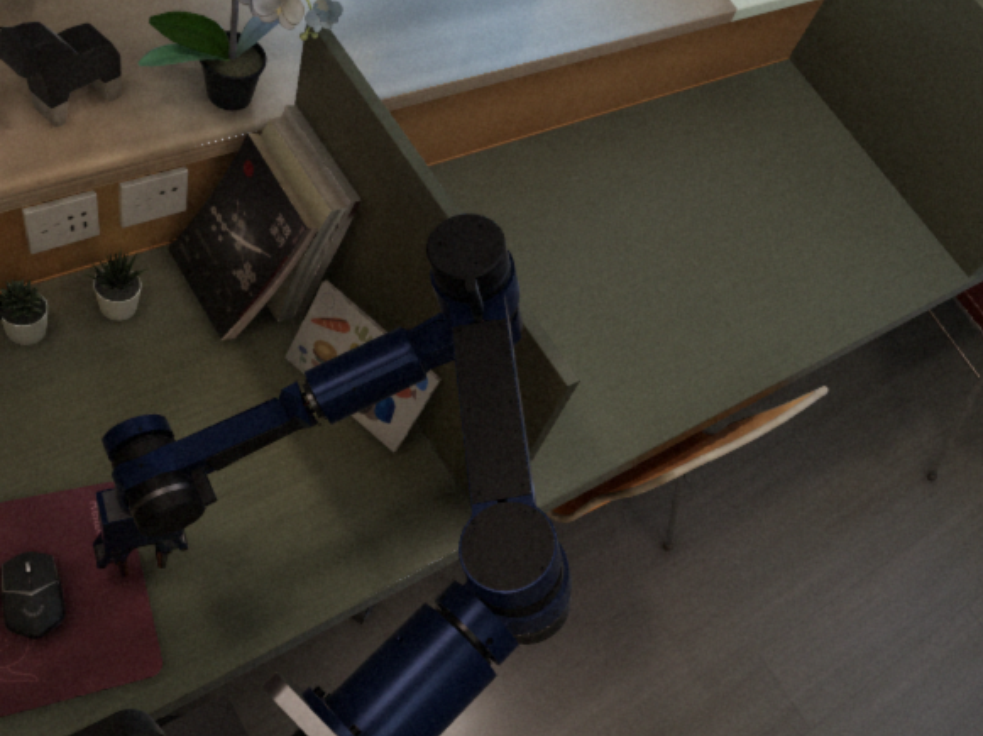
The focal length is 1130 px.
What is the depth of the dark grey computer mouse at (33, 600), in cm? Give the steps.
Real size ≈ 10.6 cm
Edge pixels: (33, 552), (33, 639)
Size in pixels = 639 - 552 = 87 px
Depth = focal length · real size / size in pixels = 1130 · 10.6 / 87 = 137.7 cm
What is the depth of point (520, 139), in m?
1.970
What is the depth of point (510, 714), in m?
2.204
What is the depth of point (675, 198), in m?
2.033
